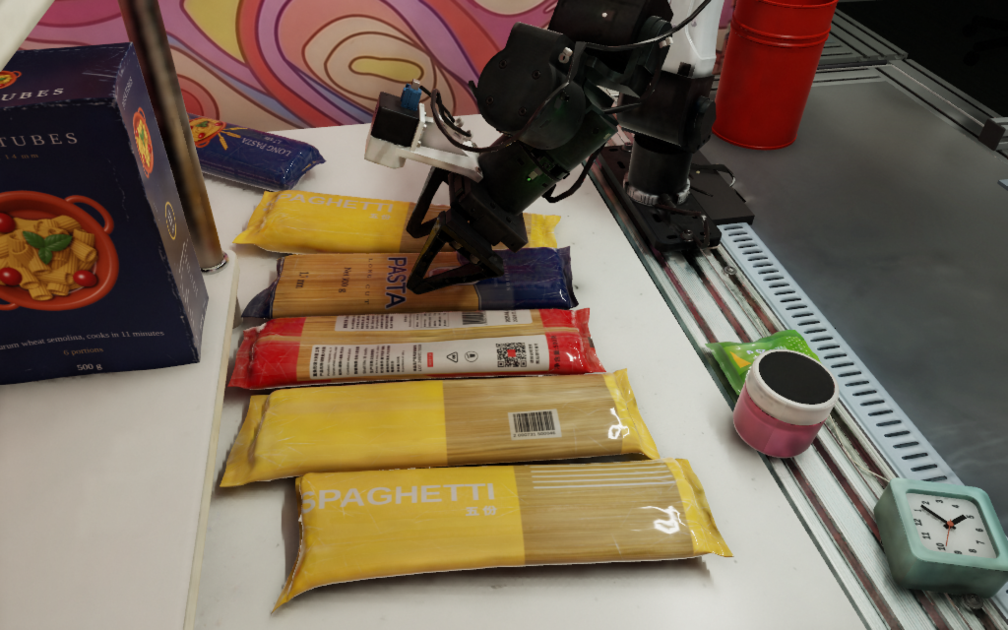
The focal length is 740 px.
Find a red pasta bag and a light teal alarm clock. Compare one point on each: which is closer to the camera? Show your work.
Red pasta bag: at (506, 333), depth ≈ 60.5 cm
Light teal alarm clock: at (922, 540), depth ≈ 47.3 cm
Comparison: 47.3 < 60.5
Answer: light teal alarm clock
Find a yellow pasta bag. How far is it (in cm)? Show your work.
Position in the image: (396, 433)
Edge pixels: (236, 439), (639, 412)
Size in the image = √((639 - 236)² + (439 - 412)²) = 404 px
Real size ≈ 29.3 cm
Depth = focal length × real size / size in the image = 740 × 29.3 / 404 = 53.7 cm
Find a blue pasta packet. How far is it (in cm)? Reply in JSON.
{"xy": [249, 149], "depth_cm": 80.9}
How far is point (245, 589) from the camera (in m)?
0.463
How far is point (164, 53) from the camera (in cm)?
48.7
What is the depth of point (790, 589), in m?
0.472
